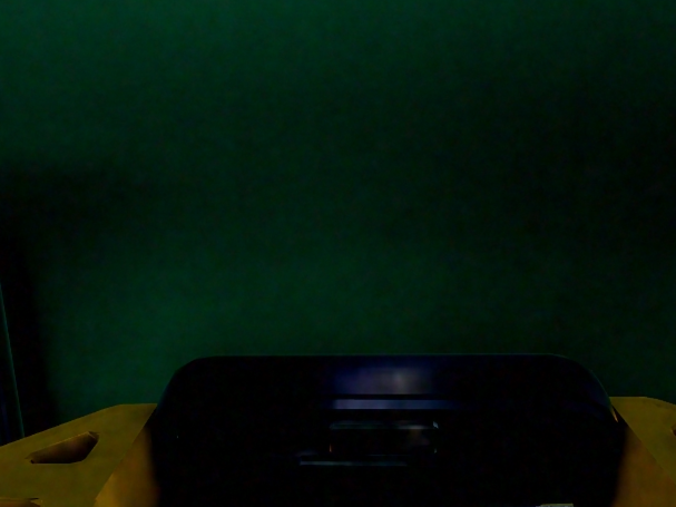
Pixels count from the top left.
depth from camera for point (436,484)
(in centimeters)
9.0
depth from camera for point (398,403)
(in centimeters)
8.3
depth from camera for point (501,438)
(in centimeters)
8.6
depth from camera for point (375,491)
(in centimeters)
9.1
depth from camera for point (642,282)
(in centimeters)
12.1
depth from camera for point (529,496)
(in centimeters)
9.1
